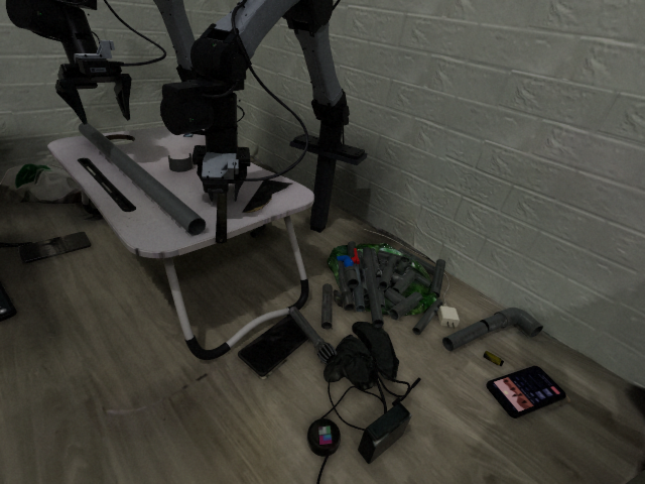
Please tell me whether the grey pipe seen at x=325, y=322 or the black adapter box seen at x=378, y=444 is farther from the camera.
the grey pipe

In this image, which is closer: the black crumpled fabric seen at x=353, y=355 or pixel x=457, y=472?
pixel x=457, y=472

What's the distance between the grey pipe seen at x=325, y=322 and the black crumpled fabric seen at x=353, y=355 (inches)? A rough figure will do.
about 4 in

